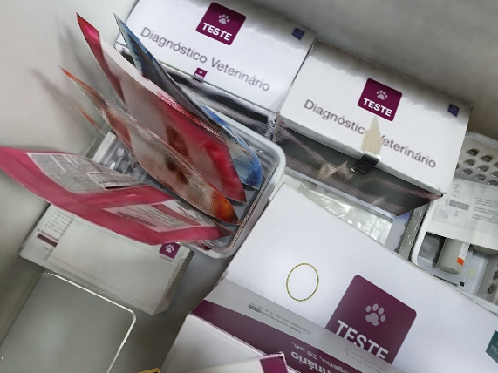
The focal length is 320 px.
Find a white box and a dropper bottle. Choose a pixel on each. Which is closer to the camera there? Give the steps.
White box: pixel (345, 142), depth ≈ 27.6 cm
Dropper bottle: pixel (453, 257), depth ≈ 33.4 cm
Depths: 27.6 < 33.4
Closer: white box
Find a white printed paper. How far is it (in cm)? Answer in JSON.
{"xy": [487, 214], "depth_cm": 34.1}
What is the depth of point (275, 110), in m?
0.285
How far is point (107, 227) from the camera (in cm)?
18.9
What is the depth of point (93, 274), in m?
0.291
